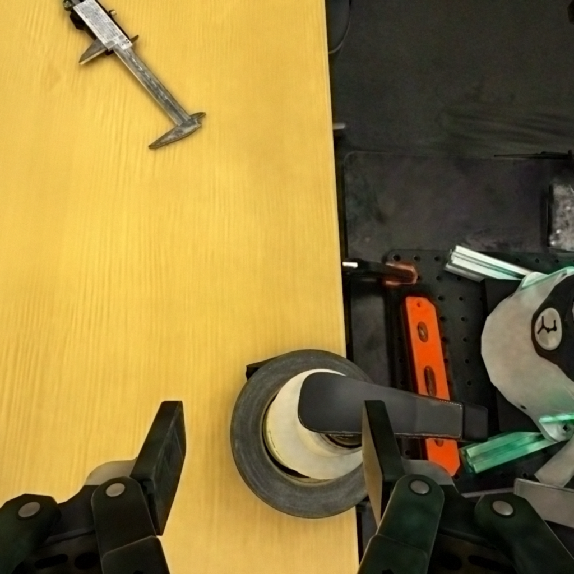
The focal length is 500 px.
estimated depth of the silver caliper at (90, 15): 53.7 centimeters
more distant: pixel (323, 269) or pixel (93, 485): pixel (323, 269)
the orange spirit level at (424, 381) distance from viewpoint: 54.1 centimeters
farther item, pixel (137, 73) vs pixel (476, 226): pixel (476, 226)
depth difference (pixel (477, 235) farther than pixel (555, 287)): 18.2 centimeters
sensor-to-pixel (497, 466) distance: 55.3 centimeters
pixel (477, 235) → the orange spirit level at (424, 381) length: 22.5 centimeters
